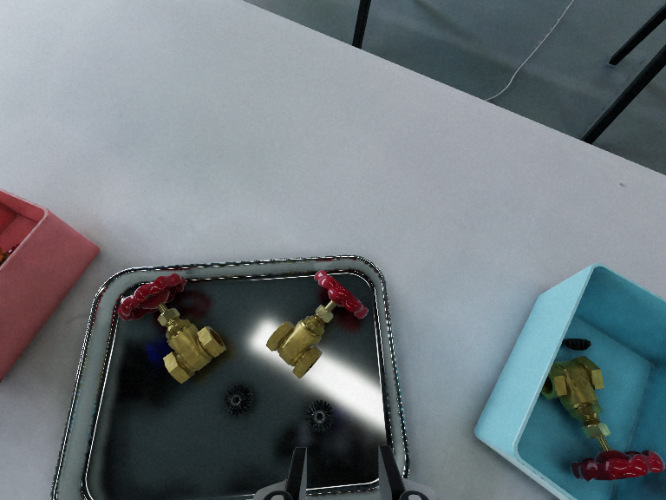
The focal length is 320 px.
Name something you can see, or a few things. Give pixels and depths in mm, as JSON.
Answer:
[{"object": "brass valve", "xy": [178, 334], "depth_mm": 230}, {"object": "black gear", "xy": [231, 400], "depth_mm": 228}]

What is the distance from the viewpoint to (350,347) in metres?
0.253

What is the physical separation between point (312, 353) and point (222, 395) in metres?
0.078

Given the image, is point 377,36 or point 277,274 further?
point 377,36

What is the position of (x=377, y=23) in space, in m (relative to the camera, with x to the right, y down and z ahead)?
(0.221, -1.117, 1.561)

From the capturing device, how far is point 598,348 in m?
0.255

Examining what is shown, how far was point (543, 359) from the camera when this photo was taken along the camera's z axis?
0.654ft

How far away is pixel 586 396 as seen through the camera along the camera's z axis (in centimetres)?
21.7

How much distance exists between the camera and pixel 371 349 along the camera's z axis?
0.829 feet

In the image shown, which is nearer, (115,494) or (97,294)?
(115,494)

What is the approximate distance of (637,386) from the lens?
244 millimetres

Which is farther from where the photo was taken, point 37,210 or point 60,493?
point 37,210

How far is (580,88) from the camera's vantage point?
55.34 inches

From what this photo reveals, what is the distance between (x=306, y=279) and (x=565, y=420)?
225 millimetres

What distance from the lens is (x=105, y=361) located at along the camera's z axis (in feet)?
0.808

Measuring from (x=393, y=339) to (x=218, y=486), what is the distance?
0.516ft

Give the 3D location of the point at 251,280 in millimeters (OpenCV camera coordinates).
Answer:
(-71, 27, 274)

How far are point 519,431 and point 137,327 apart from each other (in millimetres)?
279
